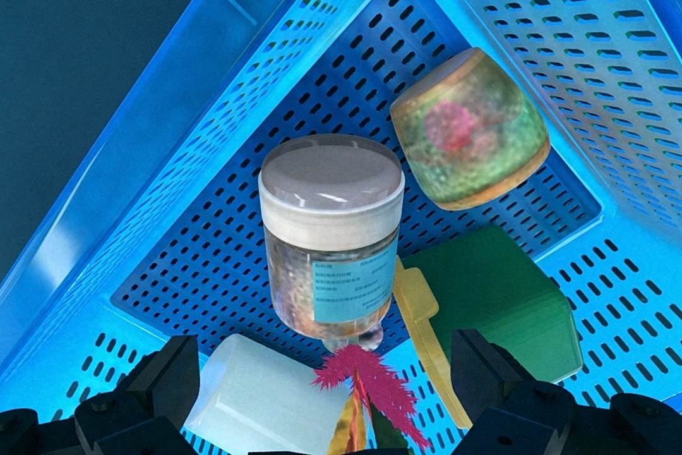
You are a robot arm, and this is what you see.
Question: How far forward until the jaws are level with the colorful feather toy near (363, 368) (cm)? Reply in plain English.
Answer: I'd say 9.8 cm.

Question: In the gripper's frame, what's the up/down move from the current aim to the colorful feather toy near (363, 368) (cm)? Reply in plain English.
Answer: 5.7 cm down in the tool frame.

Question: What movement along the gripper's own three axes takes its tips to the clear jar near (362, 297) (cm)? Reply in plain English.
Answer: 1.8 cm right, 0.3 cm up and 4.9 cm forward to reach the clear jar near (362, 297).

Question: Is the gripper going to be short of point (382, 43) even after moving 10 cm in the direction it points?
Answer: No.

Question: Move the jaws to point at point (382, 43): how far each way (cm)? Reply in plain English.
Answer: I'd say 2.7 cm right and 12.0 cm up.

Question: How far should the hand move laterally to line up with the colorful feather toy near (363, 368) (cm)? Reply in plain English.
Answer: My estimate is 2.4 cm right.

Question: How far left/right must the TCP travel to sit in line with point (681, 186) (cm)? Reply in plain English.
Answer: Best guess: 14.4 cm right.

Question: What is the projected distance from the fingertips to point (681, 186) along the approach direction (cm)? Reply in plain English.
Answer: 2.8 cm or so.

